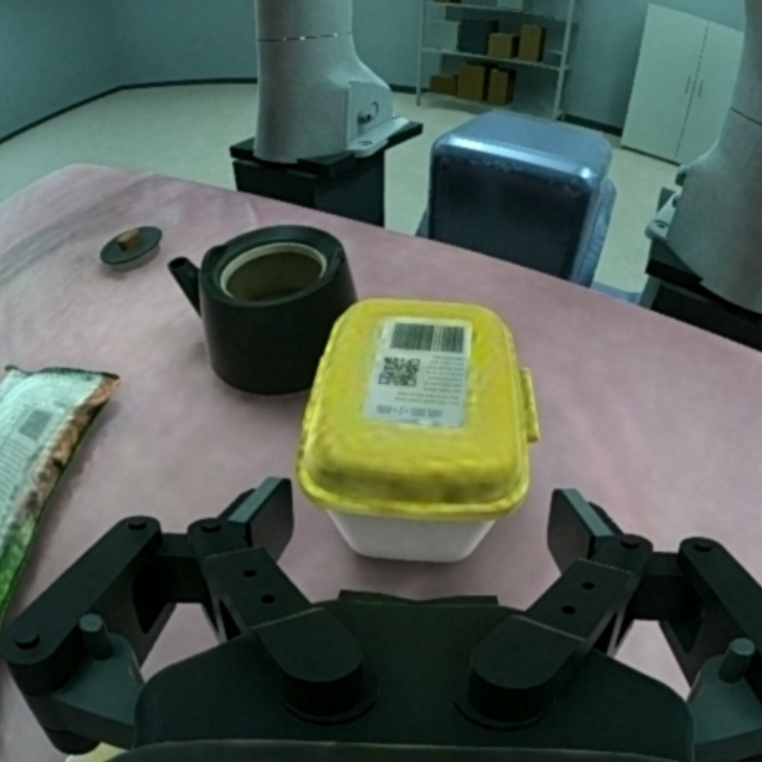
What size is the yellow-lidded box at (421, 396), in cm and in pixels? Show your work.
Real span ≈ 10.0 cm
Endpoints: (408, 560), (430, 301)
Apparent span = √((430 - 408)² + (560 - 301)²) = 260 px
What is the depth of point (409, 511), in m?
0.120
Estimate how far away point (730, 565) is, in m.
0.078
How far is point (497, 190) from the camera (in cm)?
49.3
